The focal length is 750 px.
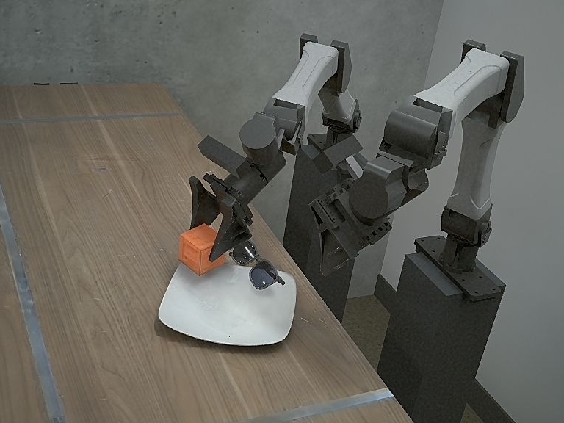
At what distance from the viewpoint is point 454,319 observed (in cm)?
138.9

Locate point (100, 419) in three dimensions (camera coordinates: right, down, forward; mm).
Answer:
(-237, 272, 986)

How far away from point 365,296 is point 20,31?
61.45 inches

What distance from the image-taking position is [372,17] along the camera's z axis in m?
2.245

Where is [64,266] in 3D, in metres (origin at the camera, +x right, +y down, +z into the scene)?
(-0.366, 0.093, 1.271)

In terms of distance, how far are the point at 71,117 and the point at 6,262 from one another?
0.624 m

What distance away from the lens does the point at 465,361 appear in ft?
4.831

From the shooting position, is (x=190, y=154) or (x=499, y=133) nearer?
(x=499, y=133)

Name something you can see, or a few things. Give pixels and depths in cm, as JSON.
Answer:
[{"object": "dark grey sunglasses", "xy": [267, 275], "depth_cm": 125.7}, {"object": "orange cube", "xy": [197, 250], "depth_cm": 121.5}]

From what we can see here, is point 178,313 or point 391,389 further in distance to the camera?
point 391,389

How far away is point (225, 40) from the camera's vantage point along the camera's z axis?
209.6 cm

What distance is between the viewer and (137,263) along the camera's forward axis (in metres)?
1.307

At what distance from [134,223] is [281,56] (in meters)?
0.947

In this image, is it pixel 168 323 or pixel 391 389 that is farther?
pixel 391 389

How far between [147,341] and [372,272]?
1.746 metres

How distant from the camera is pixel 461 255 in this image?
1.374 metres

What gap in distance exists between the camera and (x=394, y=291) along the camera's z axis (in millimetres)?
2720

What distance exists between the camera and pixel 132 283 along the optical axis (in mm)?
1253
